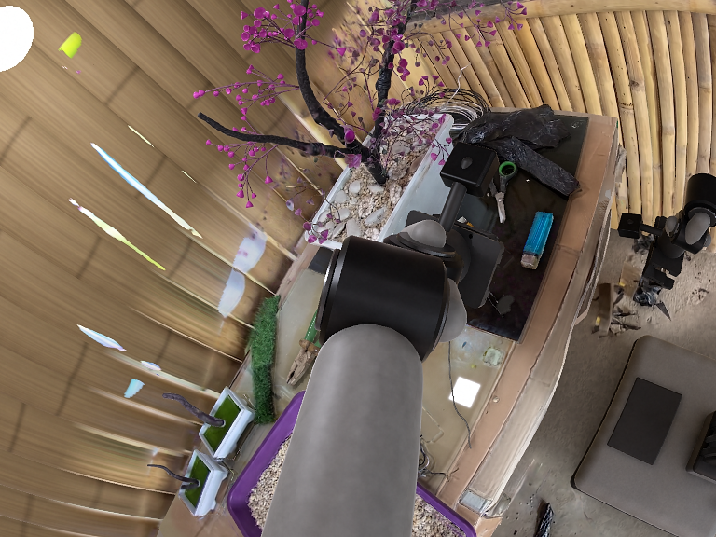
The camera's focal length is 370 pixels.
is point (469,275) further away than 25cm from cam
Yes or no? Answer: Yes.
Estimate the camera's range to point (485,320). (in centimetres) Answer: 45.4
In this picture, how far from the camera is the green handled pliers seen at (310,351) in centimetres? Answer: 56.4
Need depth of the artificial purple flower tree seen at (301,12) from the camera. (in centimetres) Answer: 22.5
